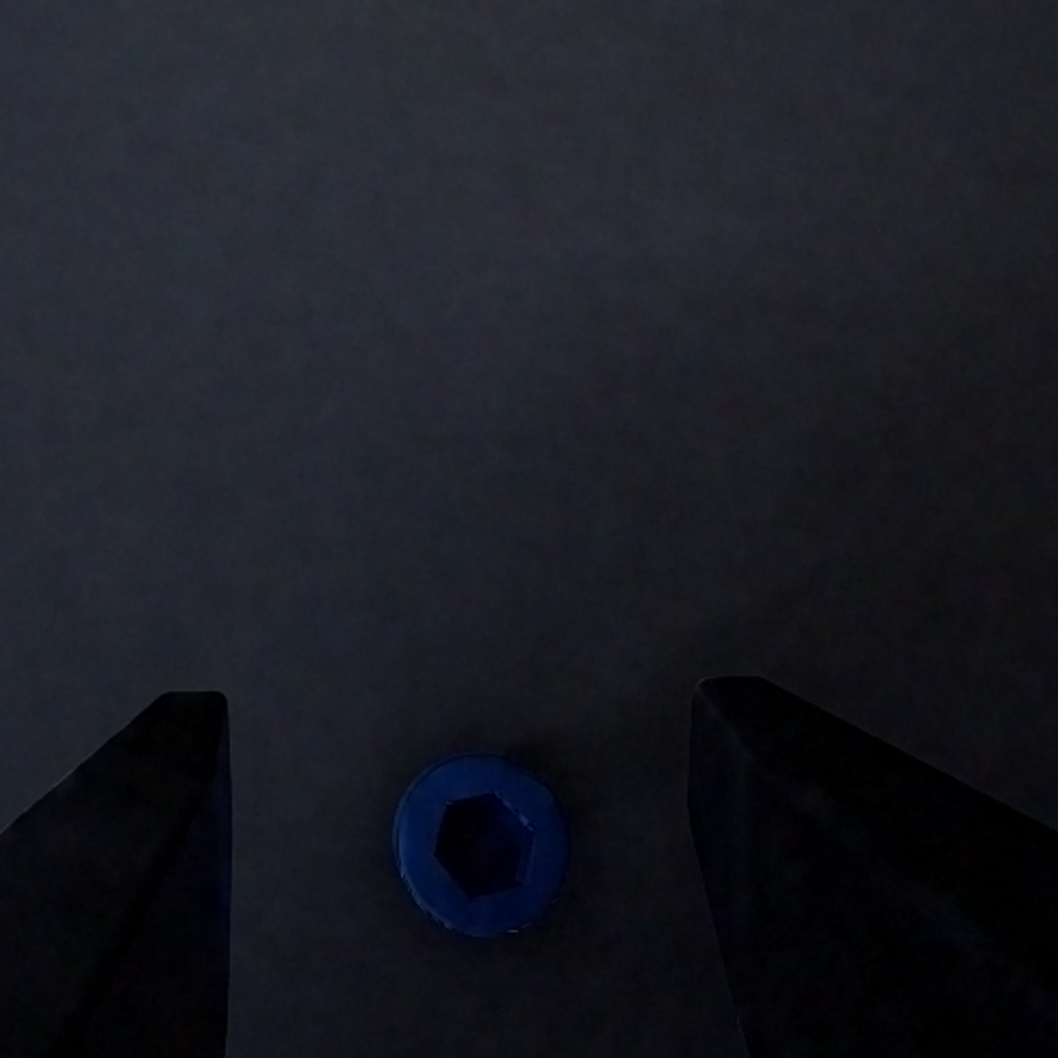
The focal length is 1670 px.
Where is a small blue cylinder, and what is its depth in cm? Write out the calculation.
Pixel: (460, 853)
Edge pixels: (482, 752), (482, 936)
Size in pixels = 936 - 752 = 184 px
True size ~ 1.3 cm
Distance = focal length * true size / size in pixels = 1670 * 1.3 / 184 = 11.8 cm
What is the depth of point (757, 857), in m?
0.092
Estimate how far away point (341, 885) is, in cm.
14.8
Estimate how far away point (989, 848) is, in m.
0.078
